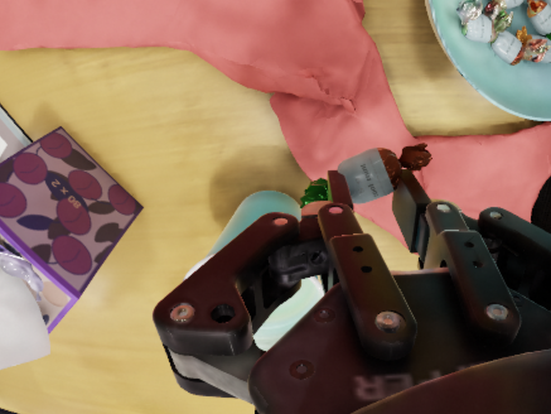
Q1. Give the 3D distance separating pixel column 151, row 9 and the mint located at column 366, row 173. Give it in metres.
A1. 0.199 m

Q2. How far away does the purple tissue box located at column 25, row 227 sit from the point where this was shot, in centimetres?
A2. Maybe 22.3 cm.

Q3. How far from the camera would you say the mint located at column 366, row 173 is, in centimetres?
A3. Maybe 15.5 cm.

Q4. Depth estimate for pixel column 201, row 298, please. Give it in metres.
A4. Its depth is about 0.089 m.

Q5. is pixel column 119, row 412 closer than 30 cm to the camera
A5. No

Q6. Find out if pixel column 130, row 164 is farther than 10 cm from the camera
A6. Yes

